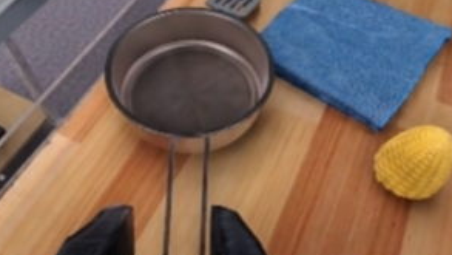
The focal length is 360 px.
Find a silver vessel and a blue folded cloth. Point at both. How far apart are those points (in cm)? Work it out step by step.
Silver vessel: pixel (182, 104), depth ≈ 22.9 cm
Blue folded cloth: pixel (366, 51), depth ≈ 24.5 cm
Offset in the image plane ≈ 12.8 cm
Depth offset = 24.5 - 22.9 = 1.6 cm
Total distance = √(offset in the image plane² + depth offset²) = √(12.8² + 1.6²) = 12.9 cm
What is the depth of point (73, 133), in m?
0.220
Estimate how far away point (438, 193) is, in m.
0.200
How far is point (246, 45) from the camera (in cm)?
23.5
